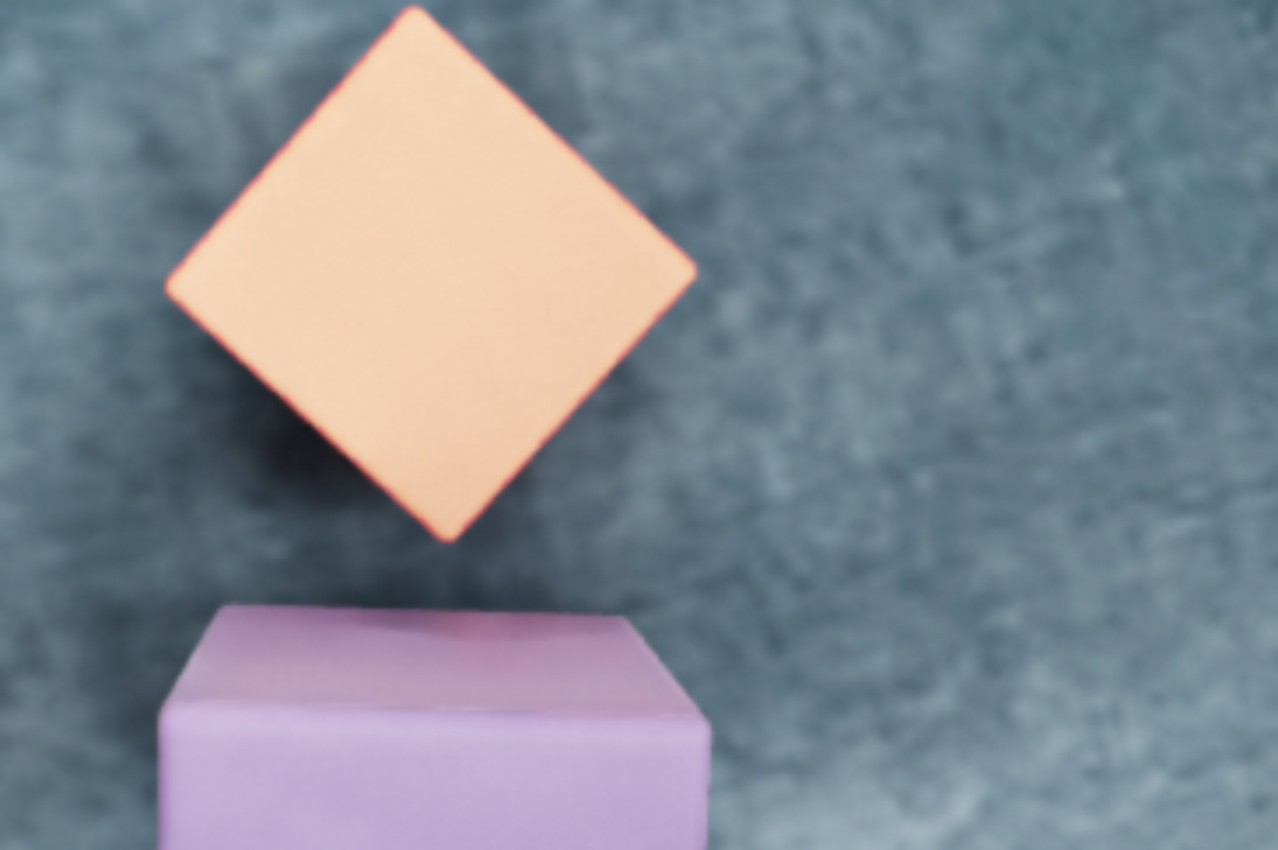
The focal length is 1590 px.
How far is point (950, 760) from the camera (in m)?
0.196
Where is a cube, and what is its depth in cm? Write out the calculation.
Location: (446, 330)
Endpoints: (285, 143), (575, 408)
Apparent size = √((575 - 285)² + (408 - 143)²) = 393 px
True size ≈ 3.8 cm
Depth = focal length × true size / apparent size = 1590 × 3.8 / 393 = 15.4 cm
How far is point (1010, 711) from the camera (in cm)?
19.5
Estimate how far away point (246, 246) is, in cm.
15.3
